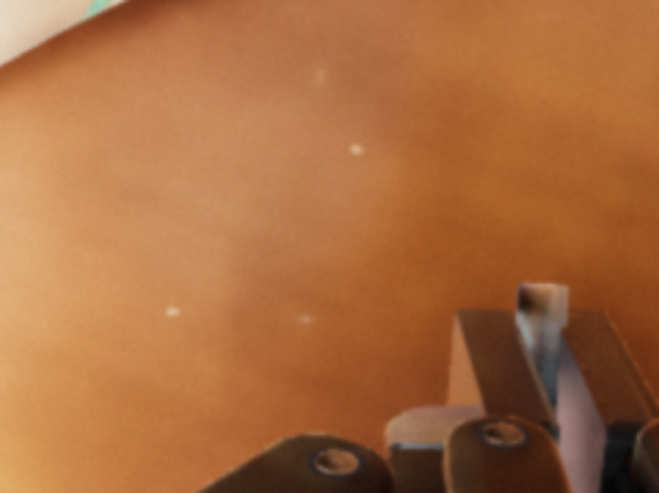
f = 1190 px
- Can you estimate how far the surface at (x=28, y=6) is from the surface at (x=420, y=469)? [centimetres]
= 11.3
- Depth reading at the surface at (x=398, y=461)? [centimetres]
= 13.2
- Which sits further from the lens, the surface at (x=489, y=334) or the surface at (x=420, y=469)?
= surface at (x=489, y=334)
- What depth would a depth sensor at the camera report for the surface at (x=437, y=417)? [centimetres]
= 14.2
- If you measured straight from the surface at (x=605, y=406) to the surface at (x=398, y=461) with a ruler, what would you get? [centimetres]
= 2.6
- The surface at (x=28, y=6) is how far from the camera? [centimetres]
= 20.1
